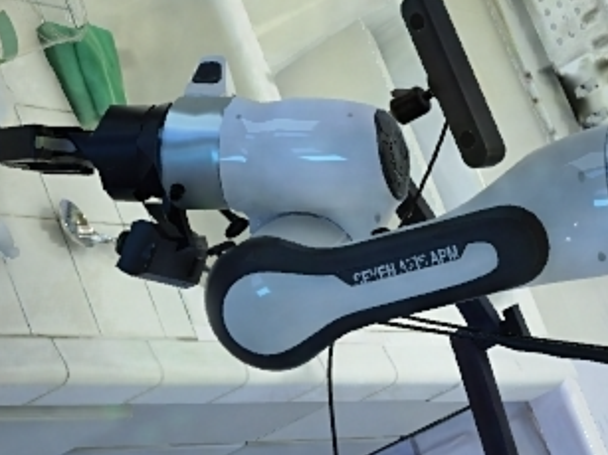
[request] Between the surface at [337, 277] and the surface at [577, 48], which is at greater depth?
[reply] the surface at [577, 48]
[request] How far into the scene is the surface at [2, 307], counting from the camera? Write numbers in words.
[reply] two hundred sixty-three centimetres
[request] Where along the depth axis is the surface at [498, 319], counting from the camera? Write numbers in words.
[reply] three hundred one centimetres
